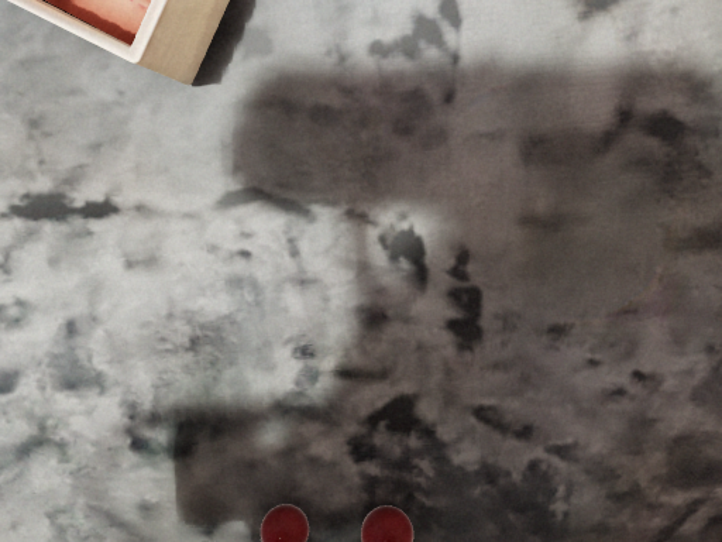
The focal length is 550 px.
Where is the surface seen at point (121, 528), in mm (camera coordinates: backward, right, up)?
(-173, -75, -81)

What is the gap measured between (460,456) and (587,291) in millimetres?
62

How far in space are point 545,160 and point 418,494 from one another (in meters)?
0.11

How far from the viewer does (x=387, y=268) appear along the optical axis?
0.16 metres

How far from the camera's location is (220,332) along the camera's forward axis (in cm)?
16.1

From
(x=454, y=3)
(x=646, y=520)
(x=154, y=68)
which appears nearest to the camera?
(x=154, y=68)

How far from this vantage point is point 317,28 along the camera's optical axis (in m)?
0.15

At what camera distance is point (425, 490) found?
17.2 centimetres

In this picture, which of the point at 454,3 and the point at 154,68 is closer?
the point at 154,68

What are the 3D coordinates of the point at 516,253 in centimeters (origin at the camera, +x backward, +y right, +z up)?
(-15.8, 4.4, 0.5)

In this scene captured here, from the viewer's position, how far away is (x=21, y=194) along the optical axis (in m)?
0.16

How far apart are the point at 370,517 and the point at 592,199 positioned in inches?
4.39

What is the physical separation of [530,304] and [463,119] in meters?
0.06

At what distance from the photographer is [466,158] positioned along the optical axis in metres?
0.15

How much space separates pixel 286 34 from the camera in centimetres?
14.8

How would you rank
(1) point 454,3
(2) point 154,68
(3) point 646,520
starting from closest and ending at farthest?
(2) point 154,68 → (1) point 454,3 → (3) point 646,520

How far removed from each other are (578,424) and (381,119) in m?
0.11

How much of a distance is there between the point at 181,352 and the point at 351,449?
5.9 cm

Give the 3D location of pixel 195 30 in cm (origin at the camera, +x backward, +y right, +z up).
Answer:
(-13.2, -4.0, 5.7)

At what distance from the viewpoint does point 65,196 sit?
0.16 m

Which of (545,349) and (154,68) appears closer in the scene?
(154,68)

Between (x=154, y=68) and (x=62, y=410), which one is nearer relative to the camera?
(x=154, y=68)

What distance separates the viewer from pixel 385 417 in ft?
0.55
